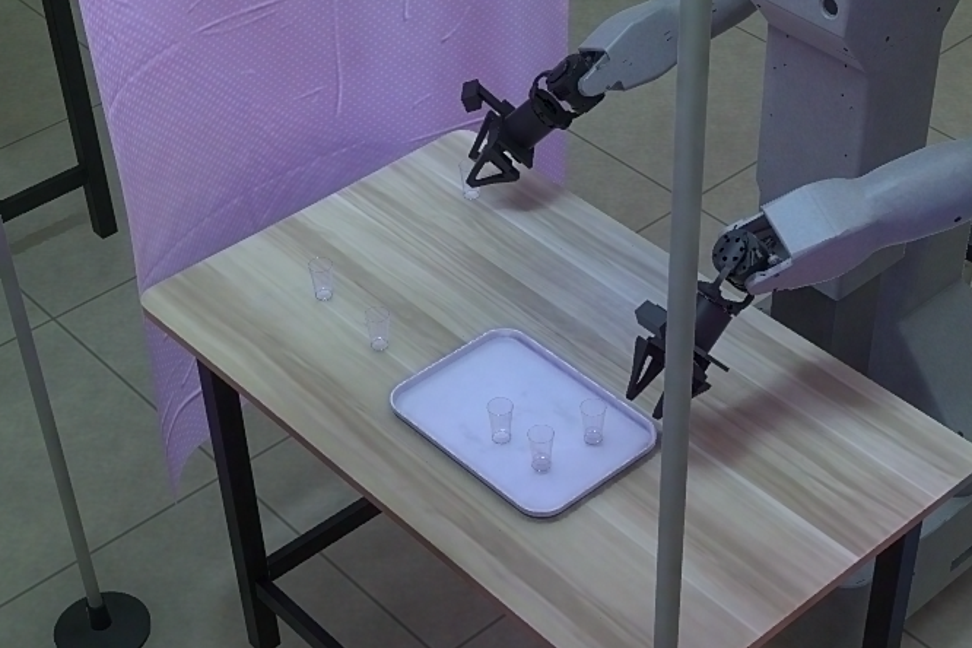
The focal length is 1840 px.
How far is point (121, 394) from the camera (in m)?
3.507
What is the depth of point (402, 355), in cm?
245.7
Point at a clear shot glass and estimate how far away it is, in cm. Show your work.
Position in the image: (499, 413)
Edges: (500, 396), (500, 443)
Span in pixels = 443 - 396 = 47 px
Real span ≈ 5.9 cm
Distance from the camera = focal length * real span / span in pixels = 1840 * 5.9 / 47 = 231.0 cm
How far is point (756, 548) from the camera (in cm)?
219.3
